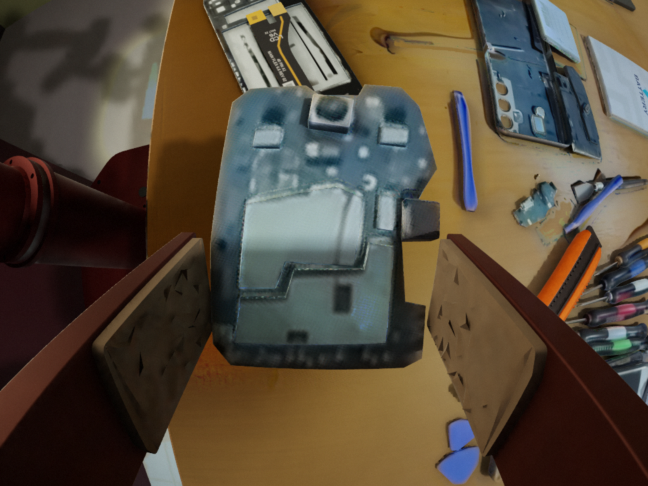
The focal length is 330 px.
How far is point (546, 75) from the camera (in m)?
0.217
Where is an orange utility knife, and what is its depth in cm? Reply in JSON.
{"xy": [567, 285], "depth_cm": 18.6}
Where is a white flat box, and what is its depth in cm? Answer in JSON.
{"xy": [610, 68], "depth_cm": 21.8}
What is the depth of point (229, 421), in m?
0.188
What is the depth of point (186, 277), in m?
0.058
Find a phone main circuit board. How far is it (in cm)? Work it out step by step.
Position in the image: (283, 168)
Endpoints: (212, 226), (439, 226)
Size in pixels = 439 − 212 = 227 px
Actual size ≈ 5.2 cm
Distance = focal length × actual size / size in pixels = 330 × 5.2 / 227 = 7.6 cm
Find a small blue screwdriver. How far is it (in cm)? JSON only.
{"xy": [619, 275], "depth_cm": 19.2}
